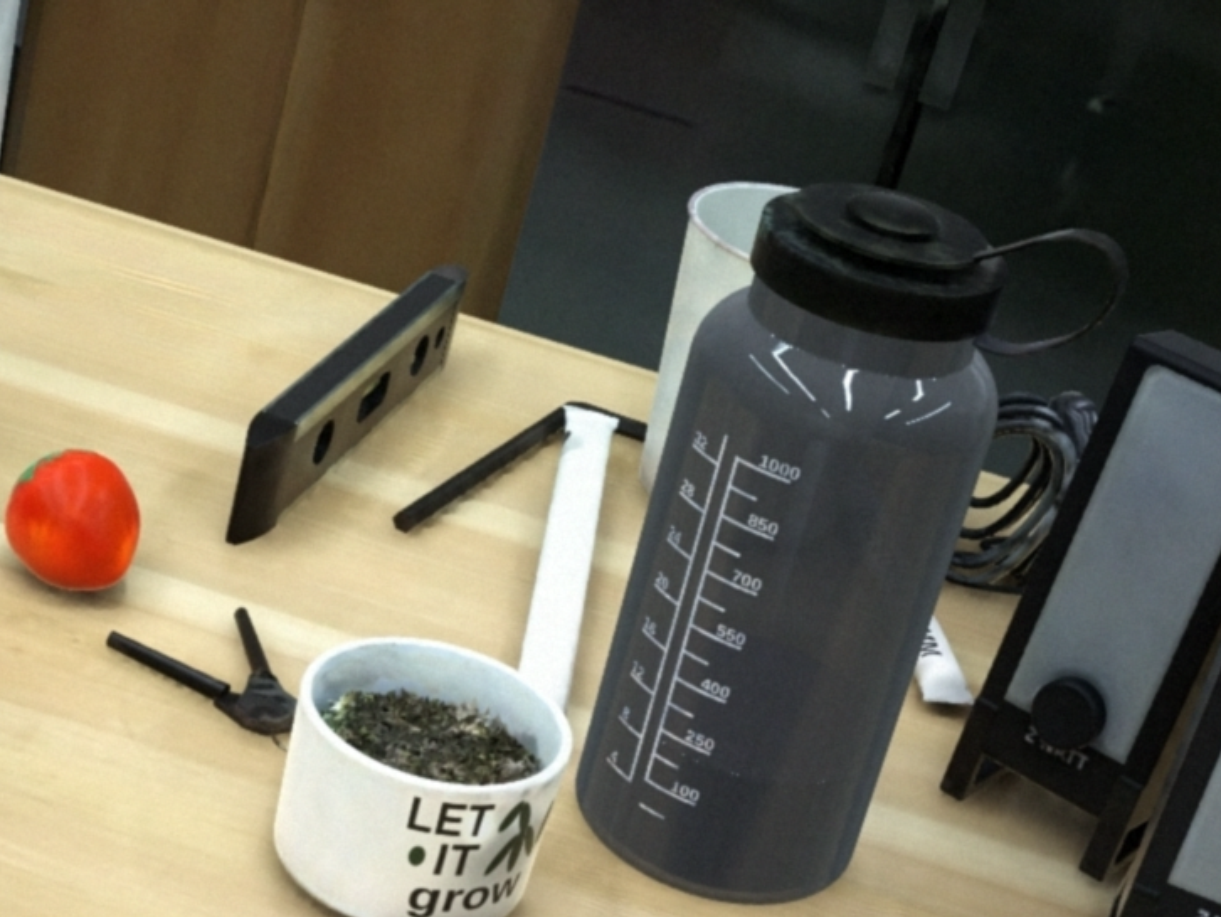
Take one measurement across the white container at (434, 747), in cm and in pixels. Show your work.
Real span ~ 7.7 cm
Opposite edges: (287, 755), (548, 820)
Span in the image = sqrt((548 - 287)**2 + (820 - 755)**2) = 269 px
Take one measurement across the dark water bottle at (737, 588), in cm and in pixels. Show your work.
Real span ~ 8.9 cm
Opposite edges: (634, 558), (923, 643)
Span in the image = sqrt((923 - 634)**2 + (643 - 558)**2) = 301 px
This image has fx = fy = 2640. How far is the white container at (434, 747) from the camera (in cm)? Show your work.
Distance = focal length * real span / span in the image = 2640 * 7.7 / 269 = 75.6 cm
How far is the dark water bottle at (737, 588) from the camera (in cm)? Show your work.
Distance = focal length * real span / span in the image = 2640 * 8.9 / 301 = 78.1 cm
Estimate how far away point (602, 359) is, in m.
1.164
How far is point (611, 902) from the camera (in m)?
0.795
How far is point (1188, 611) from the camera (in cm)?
83.3
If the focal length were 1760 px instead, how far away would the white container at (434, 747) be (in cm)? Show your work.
Distance = focal length * real span / span in the image = 1760 * 7.7 / 269 = 50.4 cm
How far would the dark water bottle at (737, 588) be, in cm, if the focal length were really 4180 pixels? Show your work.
Distance = focal length * real span / span in the image = 4180 * 8.9 / 301 = 123.6 cm
